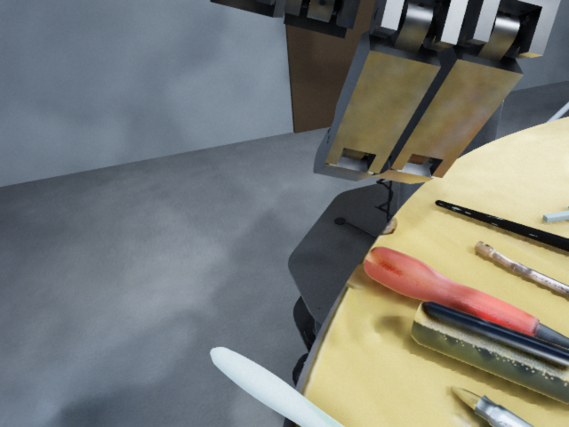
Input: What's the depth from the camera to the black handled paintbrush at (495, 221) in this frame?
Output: about 255 mm
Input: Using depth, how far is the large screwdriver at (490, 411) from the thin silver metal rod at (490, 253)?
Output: about 106 mm
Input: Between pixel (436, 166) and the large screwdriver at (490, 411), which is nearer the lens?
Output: the large screwdriver at (490, 411)
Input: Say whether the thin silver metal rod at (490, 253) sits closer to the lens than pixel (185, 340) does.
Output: yes
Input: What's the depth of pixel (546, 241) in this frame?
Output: about 236 mm
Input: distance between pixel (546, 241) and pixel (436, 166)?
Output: about 115 mm
